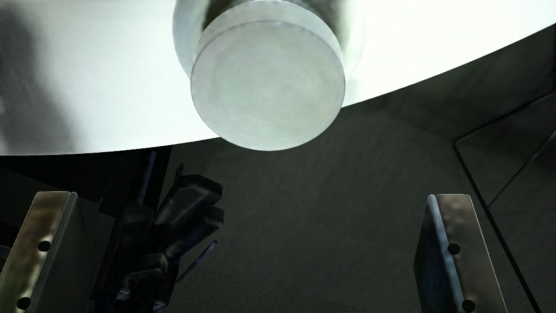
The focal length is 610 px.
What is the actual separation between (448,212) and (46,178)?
145.7cm

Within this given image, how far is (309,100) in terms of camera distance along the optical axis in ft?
0.52

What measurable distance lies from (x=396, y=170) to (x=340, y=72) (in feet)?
5.21

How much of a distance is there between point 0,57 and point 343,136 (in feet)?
4.60

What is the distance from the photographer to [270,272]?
6.590 feet

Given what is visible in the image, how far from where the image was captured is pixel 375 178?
173.0cm

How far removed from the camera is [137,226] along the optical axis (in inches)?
19.37

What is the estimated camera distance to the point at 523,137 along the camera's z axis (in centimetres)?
162.4

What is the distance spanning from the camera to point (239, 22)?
146 millimetres

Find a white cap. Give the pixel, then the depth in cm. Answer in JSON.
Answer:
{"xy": [294, 73], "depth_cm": 15.3}

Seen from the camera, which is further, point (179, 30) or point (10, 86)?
point (10, 86)

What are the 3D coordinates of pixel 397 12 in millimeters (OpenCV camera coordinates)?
(48, -59, 250)

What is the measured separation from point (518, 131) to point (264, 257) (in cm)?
85.1

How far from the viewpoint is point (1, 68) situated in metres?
0.27

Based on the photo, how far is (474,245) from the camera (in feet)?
0.33

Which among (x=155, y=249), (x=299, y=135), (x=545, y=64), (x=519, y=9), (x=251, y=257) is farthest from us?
(x=251, y=257)

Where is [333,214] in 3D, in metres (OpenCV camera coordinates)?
(0.165, 0.174, 1.828)

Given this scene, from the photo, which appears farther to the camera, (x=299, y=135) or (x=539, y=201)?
(x=539, y=201)
